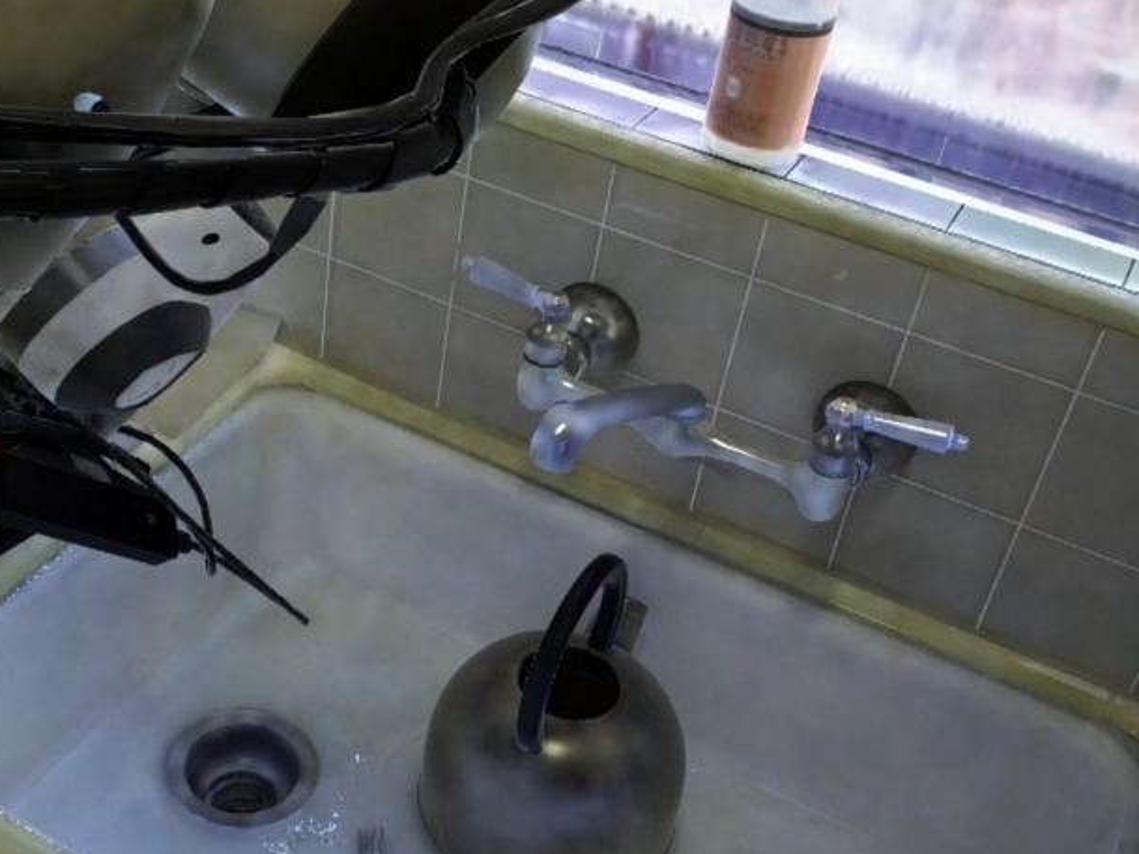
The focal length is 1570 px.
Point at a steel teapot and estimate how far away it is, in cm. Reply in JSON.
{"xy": [595, 744], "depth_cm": 105.7}
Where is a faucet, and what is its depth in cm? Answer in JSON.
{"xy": [827, 498], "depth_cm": 99.3}
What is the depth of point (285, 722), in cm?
121.5
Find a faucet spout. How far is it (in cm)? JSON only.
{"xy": [563, 428], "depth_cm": 91.2}
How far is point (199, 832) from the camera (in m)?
1.126
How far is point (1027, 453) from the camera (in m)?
1.028
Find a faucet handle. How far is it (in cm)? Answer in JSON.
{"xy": [838, 412], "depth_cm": 96.8}
